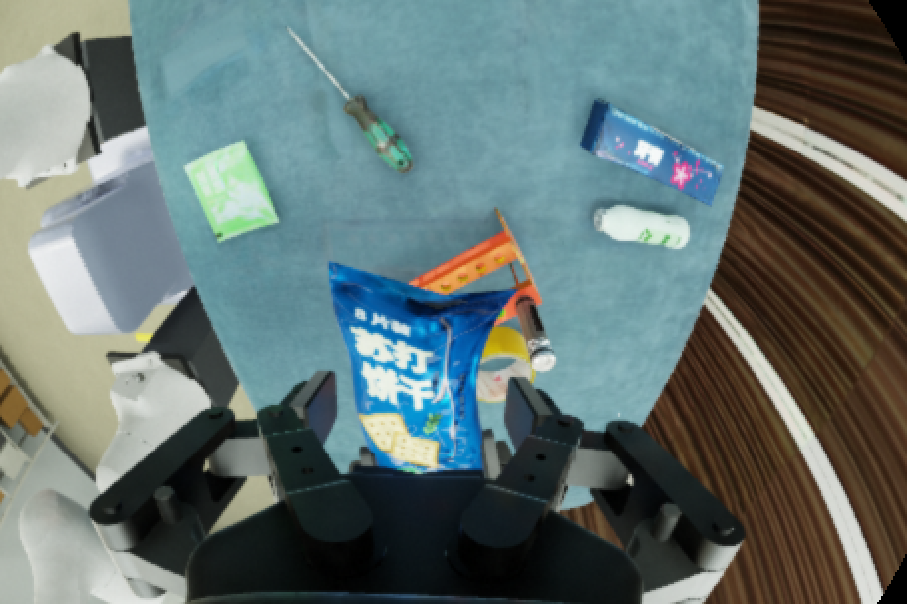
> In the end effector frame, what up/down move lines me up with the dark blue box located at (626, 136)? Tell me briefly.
165 mm up in the tool frame.
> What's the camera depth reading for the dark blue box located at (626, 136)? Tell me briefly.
283 mm, roughly.
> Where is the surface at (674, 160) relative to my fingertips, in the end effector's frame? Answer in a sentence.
Measured from the fingertips in the end effector's frame, the surface at (674, 160) lies 247 mm right, 152 mm up and 175 mm forward.
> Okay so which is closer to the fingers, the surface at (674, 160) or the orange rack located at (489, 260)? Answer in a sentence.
My pick is the orange rack located at (489, 260).
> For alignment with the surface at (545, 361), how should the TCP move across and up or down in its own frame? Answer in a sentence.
Move the gripper 85 mm right and 20 mm down.
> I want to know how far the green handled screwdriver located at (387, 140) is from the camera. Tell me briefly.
311 mm.
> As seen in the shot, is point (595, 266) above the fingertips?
Yes.
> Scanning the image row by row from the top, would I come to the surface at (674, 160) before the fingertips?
Yes.
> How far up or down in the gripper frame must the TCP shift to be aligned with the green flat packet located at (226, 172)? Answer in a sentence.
That's 140 mm up, gripper frame.
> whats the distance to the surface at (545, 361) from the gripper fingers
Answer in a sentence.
That's about 131 mm.
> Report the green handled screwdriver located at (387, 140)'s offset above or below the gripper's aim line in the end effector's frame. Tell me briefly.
Looks like 152 mm up.
